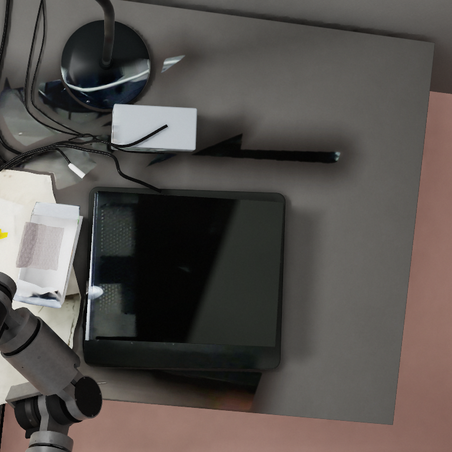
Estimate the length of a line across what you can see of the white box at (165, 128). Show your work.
True span ≈ 17.0 cm
Endpoints: (111, 126), (196, 130)
Span in pixels = √((196 − 111)² + (130 − 126)²) = 85 px
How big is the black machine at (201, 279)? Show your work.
True span ≈ 40.1 cm
Endpoints: (86, 276), (283, 282)
Span in pixels = √((283 − 86)² + (282 − 276)²) = 197 px
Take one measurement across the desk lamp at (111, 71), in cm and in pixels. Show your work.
True span ≈ 18.7 cm
Endpoints: (76, 29), (134, 99)
Span in pixels = √((134 − 76)² + (99 − 29)²) = 91 px
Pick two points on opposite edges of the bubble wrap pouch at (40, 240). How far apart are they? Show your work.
True span ≈ 8.6 cm
Endpoints: (36, 268), (43, 226)
Span in pixels = √((43 − 36)² + (268 − 226)²) = 43 px
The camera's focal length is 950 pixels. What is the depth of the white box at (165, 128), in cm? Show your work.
Depth = focal length × true span / span in pixels = 950 × 17.0 / 85 = 190.0 cm
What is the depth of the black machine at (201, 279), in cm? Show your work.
Depth = focal length × true span / span in pixels = 950 × 40.1 / 197 = 193.4 cm
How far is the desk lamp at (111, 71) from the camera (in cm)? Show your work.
Depth = focal length × true span / span in pixels = 950 × 18.7 / 91 = 195.2 cm
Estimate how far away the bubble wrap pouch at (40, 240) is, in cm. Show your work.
Depth = focal length × true span / span in pixels = 950 × 8.6 / 43 = 190.0 cm
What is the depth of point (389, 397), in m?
2.09
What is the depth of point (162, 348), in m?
2.01
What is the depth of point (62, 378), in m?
1.56
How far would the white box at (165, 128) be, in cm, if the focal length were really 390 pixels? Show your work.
Depth = focal length × true span / span in pixels = 390 × 17.0 / 85 = 78.0 cm
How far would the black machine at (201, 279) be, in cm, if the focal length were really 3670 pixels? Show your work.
Depth = focal length × true span / span in pixels = 3670 × 40.1 / 197 = 747.0 cm
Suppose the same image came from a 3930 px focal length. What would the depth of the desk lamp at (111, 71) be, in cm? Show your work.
Depth = focal length × true span / span in pixels = 3930 × 18.7 / 91 = 807.6 cm
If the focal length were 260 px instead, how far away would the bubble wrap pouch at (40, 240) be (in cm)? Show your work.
Depth = focal length × true span / span in pixels = 260 × 8.6 / 43 = 52.0 cm
